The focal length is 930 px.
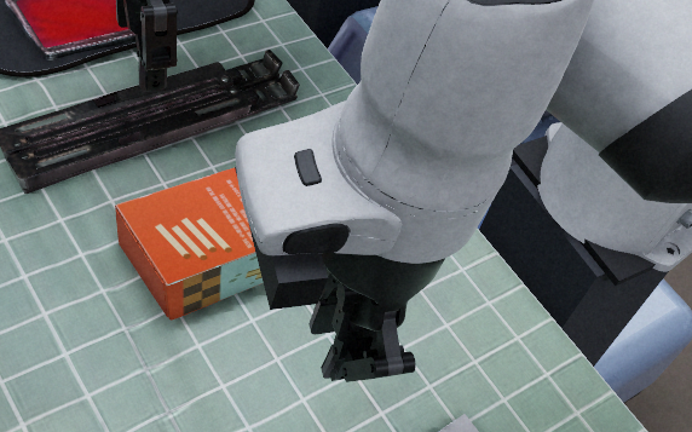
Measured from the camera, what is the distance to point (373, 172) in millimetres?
435

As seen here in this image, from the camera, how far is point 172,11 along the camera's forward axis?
0.708 meters

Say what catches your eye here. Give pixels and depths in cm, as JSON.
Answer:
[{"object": "red ink pad case", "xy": [58, 22], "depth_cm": 88.7}, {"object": "black folded laptop stand", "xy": [96, 145], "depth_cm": 80.2}]

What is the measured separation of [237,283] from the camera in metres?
0.747

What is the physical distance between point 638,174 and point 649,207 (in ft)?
1.317

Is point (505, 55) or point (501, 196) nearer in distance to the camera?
point (505, 55)

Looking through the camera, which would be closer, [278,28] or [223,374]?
[223,374]

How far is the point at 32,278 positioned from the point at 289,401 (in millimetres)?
220

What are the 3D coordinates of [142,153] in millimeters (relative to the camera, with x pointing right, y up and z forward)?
(-178, 55, 826)

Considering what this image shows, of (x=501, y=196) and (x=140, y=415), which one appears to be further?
(x=501, y=196)

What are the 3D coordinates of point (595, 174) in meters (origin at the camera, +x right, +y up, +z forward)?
(0.222, 0.036, 0.821)

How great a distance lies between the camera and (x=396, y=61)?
38.7 cm

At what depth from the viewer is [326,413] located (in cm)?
70.8

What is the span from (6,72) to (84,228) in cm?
18.4

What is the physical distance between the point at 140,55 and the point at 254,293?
21.2 cm

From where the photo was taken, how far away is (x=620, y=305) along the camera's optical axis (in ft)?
3.148

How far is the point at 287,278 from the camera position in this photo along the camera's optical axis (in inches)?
17.84

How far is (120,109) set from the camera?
83.5 cm
